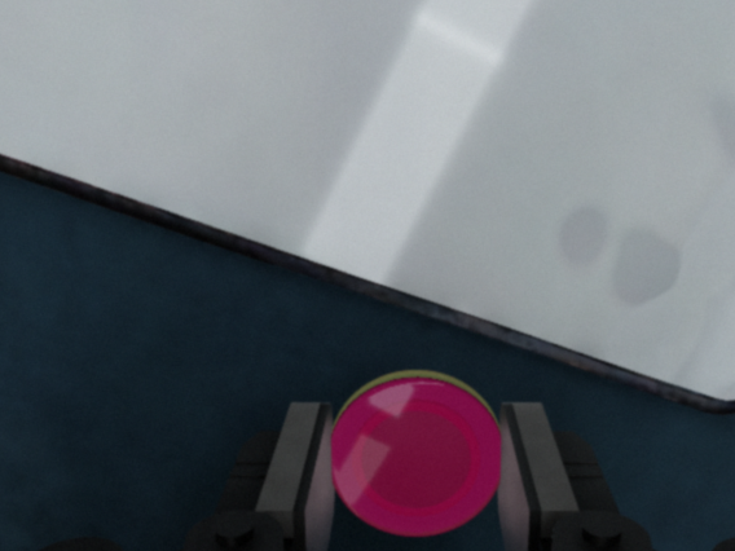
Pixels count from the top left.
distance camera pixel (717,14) 17.2 centimetres
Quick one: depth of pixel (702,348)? 19.3 centimetres
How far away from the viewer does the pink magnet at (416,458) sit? 15.2 centimetres
